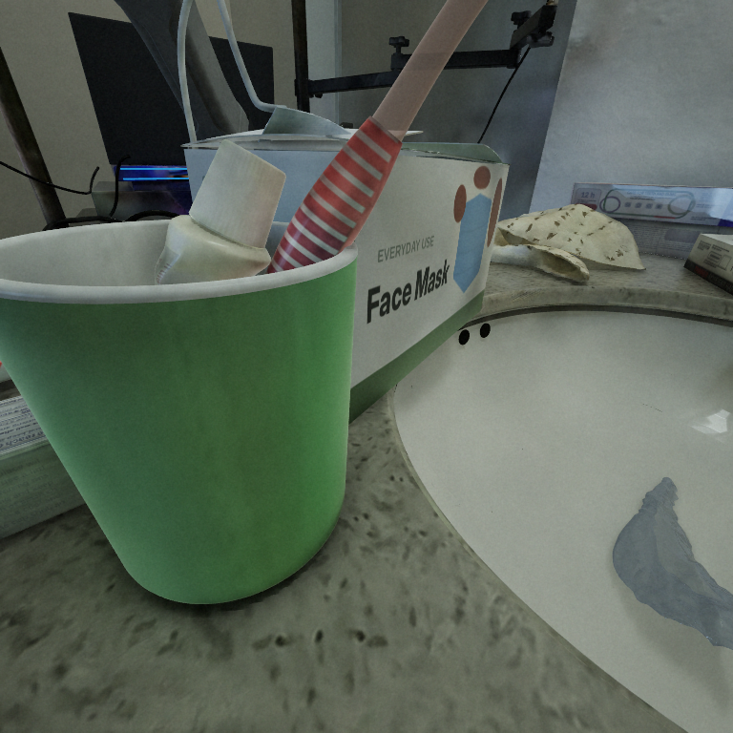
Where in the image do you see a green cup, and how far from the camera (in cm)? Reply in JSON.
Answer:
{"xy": [125, 388], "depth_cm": 5.6}

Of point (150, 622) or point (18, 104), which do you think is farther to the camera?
point (18, 104)

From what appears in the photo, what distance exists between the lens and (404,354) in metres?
0.187

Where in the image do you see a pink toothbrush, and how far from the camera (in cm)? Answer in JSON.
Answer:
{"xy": [374, 142], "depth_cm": 6.9}

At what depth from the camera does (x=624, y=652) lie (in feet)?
0.659

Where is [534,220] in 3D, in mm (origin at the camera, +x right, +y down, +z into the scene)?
(209, -182, 447)

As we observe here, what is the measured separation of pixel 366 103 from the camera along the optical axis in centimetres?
124.3

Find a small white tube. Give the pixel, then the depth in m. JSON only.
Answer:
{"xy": [240, 201], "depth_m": 0.077}

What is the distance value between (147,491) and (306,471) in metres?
0.031

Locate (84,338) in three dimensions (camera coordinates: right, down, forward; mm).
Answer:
(-40, -4, 51)

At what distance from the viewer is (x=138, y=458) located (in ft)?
0.208

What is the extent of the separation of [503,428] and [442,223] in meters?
0.227

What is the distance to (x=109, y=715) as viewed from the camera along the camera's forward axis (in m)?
0.075

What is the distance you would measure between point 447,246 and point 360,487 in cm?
12.9

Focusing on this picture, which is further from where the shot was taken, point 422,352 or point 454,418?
point 454,418

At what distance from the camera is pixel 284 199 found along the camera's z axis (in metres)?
0.133

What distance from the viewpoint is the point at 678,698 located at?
186mm

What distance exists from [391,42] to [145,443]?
35.61 inches

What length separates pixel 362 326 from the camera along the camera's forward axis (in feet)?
0.475

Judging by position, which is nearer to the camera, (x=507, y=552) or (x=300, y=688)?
(x=300, y=688)

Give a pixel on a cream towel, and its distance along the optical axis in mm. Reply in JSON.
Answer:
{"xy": [558, 229], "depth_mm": 444}
